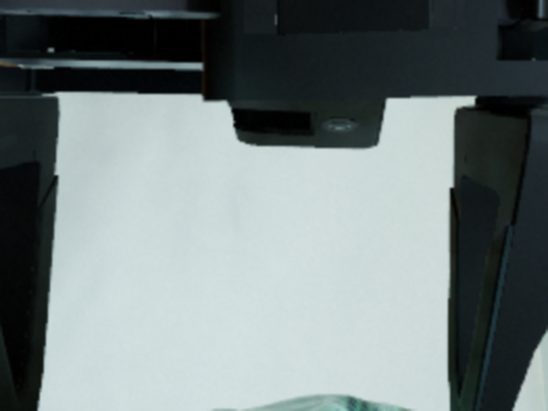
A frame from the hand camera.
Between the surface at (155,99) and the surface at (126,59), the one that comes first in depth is the surface at (126,59).
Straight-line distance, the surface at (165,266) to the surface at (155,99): 0.126 metres.
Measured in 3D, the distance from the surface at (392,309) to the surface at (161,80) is 0.402 metres.
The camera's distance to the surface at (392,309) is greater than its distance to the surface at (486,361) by 0.408 metres.
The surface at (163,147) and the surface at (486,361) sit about 0.480 metres from each other.
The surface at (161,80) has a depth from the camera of 0.182 metres.
